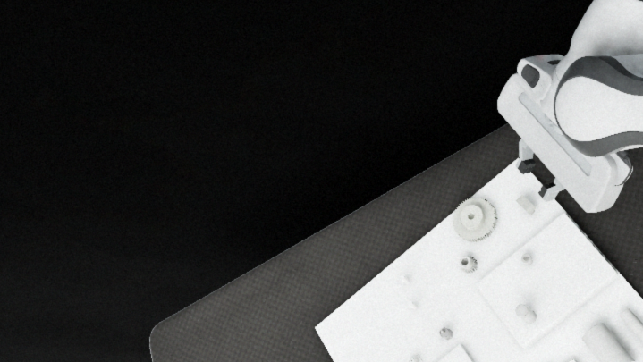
Seen from the camera, the spot at pixel <500, 306> lies at a depth of 1068 mm.
The large grey gear at <469, 219> appears at a camera distance of 1124 mm.
The real-world distance between the thick grey cylinder at <601, 334> and the large grey gear at <469, 219> is approximately 238 mm.
Measured point to point, the spot at pixel <500, 306> and the spot at pixel <494, 216> are 125 mm apart.
The camera sees the thick grey cylinder at <601, 334> at a depth of 973 mm.
